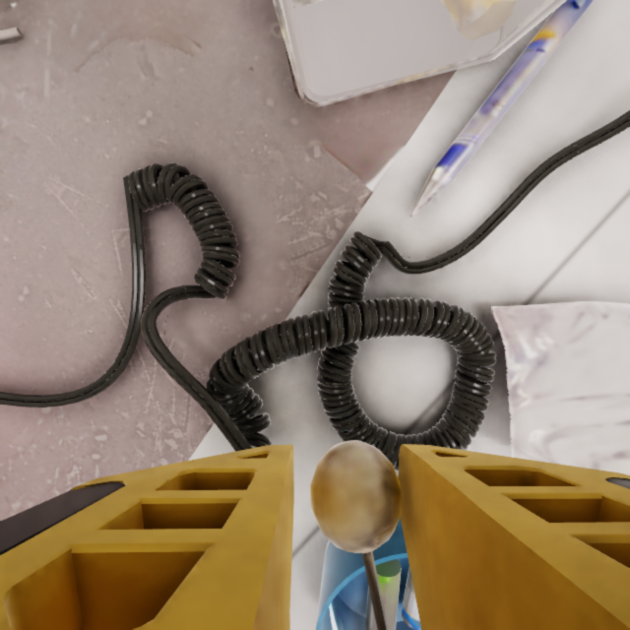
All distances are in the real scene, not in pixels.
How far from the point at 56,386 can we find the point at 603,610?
165 millimetres

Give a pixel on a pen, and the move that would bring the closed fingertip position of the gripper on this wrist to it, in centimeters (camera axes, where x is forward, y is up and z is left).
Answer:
(462,147), offset (4.5, 8.7, -4.3)

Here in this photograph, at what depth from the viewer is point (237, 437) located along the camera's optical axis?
10.6 cm

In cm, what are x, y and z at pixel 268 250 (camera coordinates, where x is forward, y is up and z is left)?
(13.1, 2.4, 1.7)

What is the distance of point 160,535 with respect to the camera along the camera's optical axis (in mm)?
30

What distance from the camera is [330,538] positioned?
0.216ft

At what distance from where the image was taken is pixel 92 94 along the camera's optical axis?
0.12 m

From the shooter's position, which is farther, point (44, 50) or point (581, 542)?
point (44, 50)

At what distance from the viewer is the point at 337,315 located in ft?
0.37

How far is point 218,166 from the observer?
0.13 meters

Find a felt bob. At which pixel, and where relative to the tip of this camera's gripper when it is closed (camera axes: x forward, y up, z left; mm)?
(347, 498), offset (-11, -1, 1)

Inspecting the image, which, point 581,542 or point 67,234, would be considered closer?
point 581,542

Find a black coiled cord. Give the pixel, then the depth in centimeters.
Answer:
[404,321], 11.4 centimeters

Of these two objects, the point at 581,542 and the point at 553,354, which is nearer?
the point at 581,542

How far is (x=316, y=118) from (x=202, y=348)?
0.09 meters

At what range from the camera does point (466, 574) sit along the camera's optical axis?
3.8cm

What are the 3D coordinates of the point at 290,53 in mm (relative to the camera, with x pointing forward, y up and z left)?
(89, 66, 6)

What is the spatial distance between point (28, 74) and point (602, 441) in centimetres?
23.2

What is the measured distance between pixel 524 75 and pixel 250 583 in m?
0.15

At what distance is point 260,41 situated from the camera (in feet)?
0.40
